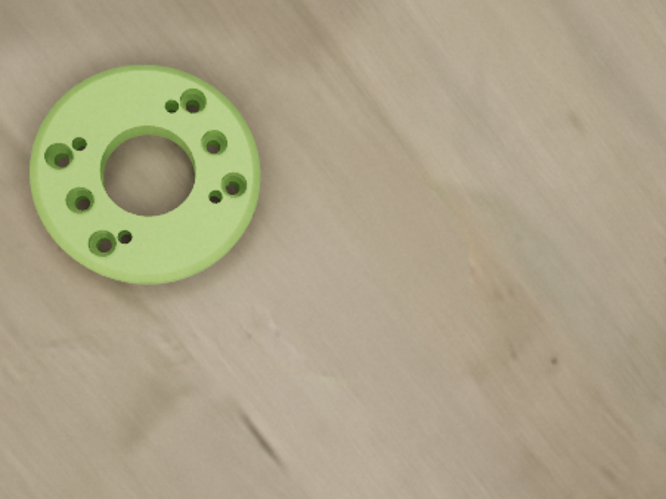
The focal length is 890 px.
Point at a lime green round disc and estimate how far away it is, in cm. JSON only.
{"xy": [189, 238], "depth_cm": 36.5}
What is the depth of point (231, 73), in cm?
39.5
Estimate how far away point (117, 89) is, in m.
0.362
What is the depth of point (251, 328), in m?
0.388
